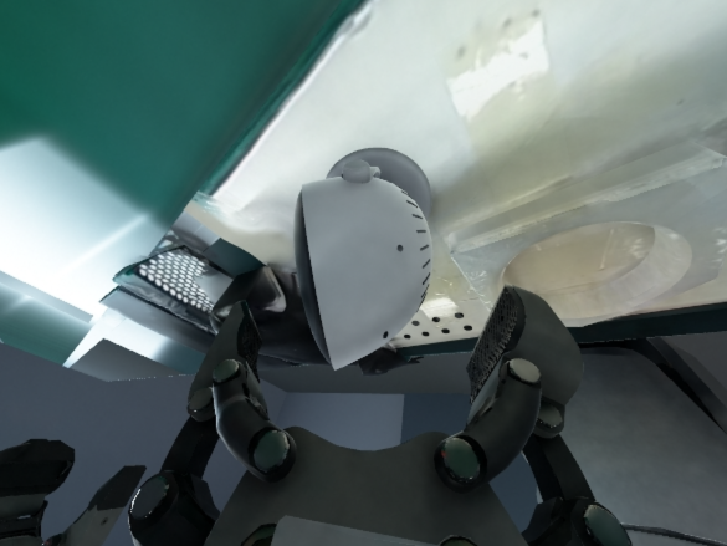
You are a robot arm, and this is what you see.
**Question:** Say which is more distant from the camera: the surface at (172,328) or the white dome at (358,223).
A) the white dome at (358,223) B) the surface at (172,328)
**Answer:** B

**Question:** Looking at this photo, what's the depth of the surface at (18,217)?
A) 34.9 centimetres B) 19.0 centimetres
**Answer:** A

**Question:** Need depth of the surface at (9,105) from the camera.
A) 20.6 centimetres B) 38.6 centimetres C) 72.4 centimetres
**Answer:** A

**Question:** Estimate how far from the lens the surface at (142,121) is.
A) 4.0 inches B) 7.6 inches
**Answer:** B

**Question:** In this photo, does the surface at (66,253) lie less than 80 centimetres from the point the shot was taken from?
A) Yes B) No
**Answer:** A

